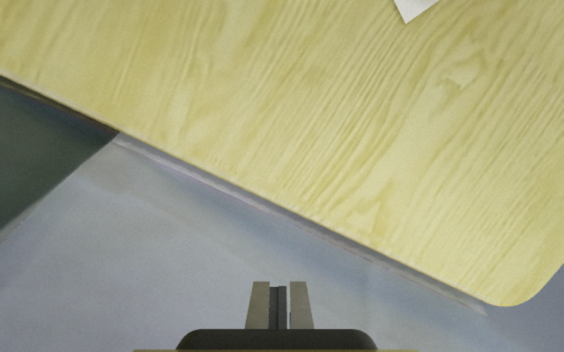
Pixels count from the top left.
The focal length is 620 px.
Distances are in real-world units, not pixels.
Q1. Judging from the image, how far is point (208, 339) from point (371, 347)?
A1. Looks like 18 millimetres.

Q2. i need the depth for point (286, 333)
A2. Roughly 72 millimetres from the viewpoint.

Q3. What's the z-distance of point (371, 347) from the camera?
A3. The camera is 67 millimetres from point (371, 347).

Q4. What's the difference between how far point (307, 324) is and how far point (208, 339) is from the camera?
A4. 70 millimetres.

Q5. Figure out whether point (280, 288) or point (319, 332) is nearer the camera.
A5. Point (319, 332) is closer to the camera.

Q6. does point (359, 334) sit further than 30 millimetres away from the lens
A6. Yes.

